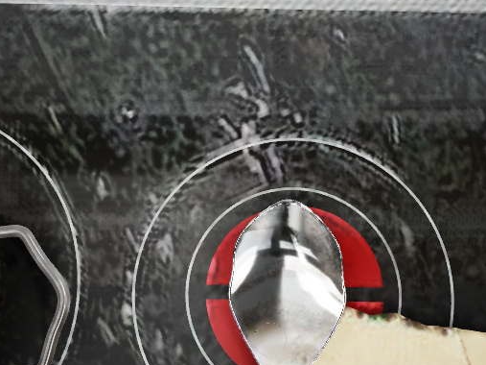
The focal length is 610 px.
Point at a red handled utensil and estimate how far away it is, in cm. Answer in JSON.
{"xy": [306, 282], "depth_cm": 16.7}
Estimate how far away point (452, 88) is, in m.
0.183
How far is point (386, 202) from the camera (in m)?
0.177
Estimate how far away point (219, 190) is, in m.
0.177
